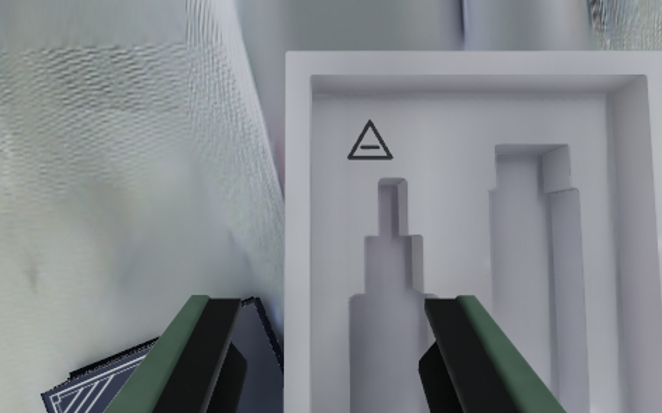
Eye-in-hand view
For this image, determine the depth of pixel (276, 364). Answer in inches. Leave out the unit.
12.5
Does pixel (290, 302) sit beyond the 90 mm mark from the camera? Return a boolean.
True
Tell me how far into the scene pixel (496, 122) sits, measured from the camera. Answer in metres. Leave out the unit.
0.154
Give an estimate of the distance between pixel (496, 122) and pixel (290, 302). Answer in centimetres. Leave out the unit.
10.4
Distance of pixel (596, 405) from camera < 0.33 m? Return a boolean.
True
